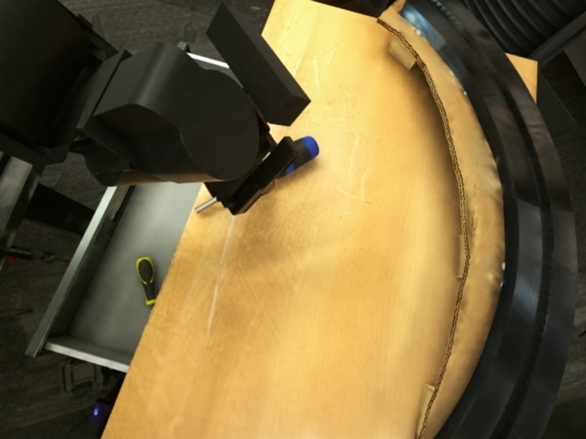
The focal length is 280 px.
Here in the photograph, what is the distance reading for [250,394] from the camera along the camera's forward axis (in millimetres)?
318

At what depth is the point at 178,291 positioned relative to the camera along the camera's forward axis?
1.126 feet

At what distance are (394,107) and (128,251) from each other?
546 mm

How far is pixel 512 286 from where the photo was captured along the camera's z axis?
29.9 centimetres

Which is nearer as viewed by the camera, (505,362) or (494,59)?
(505,362)

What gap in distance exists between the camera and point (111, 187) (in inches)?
20.11

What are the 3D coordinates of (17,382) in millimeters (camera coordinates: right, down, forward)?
(-1035, 614, 1057)

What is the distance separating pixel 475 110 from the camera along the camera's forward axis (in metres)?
0.373

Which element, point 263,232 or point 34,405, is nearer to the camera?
point 263,232

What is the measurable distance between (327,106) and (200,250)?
280mm

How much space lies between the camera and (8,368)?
1.068 m

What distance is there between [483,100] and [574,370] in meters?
1.487

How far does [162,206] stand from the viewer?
1.907 feet

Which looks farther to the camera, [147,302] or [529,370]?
[147,302]

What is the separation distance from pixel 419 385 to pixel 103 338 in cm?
52.3

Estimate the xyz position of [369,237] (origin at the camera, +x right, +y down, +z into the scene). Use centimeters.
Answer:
(10.2, 2.4, 37.6)

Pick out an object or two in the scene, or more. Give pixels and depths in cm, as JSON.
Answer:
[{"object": "curved black strip", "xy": [474, 98], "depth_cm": 37.0}]

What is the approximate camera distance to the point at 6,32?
12.7 cm
